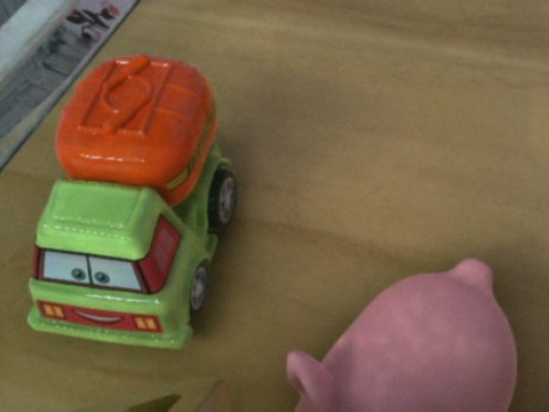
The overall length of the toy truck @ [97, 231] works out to 55 mm.
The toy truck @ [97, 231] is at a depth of 102 mm.
